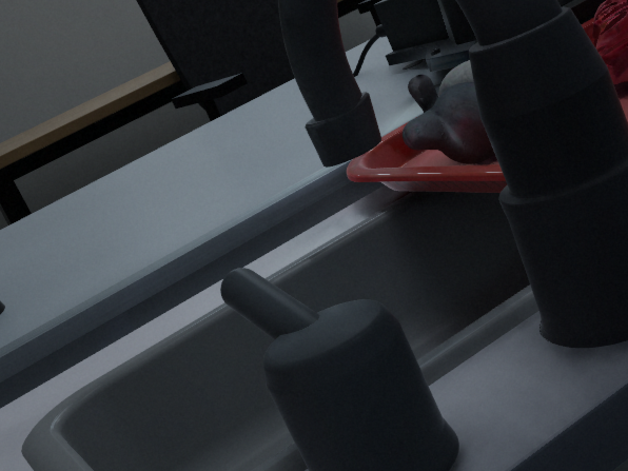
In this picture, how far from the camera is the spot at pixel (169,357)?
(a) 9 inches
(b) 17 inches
b
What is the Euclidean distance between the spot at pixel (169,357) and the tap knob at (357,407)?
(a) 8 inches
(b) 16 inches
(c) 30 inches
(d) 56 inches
a
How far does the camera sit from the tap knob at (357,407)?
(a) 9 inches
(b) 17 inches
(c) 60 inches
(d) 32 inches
a
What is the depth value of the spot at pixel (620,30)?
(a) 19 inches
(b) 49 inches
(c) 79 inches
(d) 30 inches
a
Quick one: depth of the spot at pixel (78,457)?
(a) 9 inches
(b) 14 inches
b
